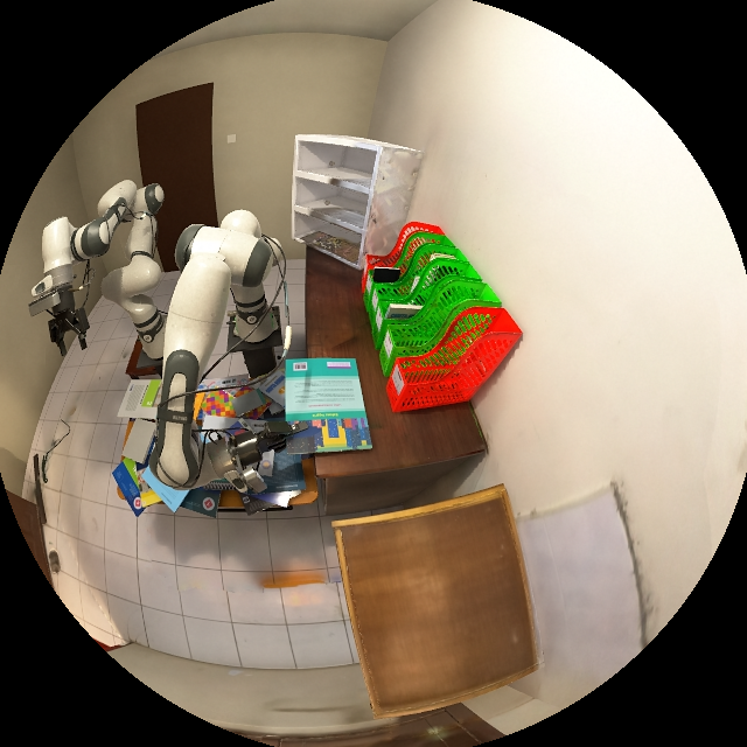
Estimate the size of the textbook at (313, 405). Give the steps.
Physical size ≈ 19.3 cm
Edges: (286, 407), (362, 402)
Size in pixels = √((362 − 286)² + (407 − 402)²) = 76 px
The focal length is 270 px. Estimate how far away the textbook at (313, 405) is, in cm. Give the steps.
Distance from the camera = focal length × physical size ÷ size in pixels = 270 × 19.3 ÷ 76 = 68.6 cm
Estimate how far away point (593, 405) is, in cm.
35.8
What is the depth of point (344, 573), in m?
0.464
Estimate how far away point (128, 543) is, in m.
0.840
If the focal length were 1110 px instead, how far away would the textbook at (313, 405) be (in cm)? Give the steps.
Distance from the camera = focal length × physical size ÷ size in pixels = 1110 × 19.3 ÷ 76 = 281.9 cm
